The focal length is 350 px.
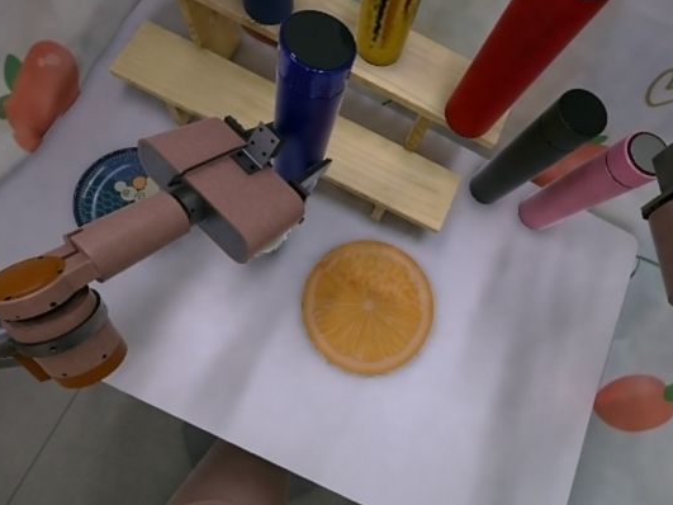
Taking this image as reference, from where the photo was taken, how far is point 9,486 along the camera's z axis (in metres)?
1.083

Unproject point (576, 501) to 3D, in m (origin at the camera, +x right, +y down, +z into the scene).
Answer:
(0.392, 0.405, 0.542)

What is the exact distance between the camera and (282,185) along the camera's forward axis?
14.28 inches

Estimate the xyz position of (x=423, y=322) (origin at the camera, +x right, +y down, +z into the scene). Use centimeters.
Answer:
(14.2, 11.3, 54.8)

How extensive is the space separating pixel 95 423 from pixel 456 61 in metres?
1.390

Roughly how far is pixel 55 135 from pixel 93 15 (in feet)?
0.644

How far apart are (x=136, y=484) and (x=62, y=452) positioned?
0.804ft

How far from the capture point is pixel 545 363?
56.1cm

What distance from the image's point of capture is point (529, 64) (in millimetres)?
316

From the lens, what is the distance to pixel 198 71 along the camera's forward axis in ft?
1.785

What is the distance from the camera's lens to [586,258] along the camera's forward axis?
0.610m

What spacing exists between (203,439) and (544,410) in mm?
1017

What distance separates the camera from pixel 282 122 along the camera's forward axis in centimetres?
35.5

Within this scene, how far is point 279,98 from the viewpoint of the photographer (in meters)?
0.332

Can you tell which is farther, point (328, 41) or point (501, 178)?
point (501, 178)

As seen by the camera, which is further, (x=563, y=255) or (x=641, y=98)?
(x=563, y=255)

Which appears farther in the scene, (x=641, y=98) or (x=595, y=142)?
(x=595, y=142)
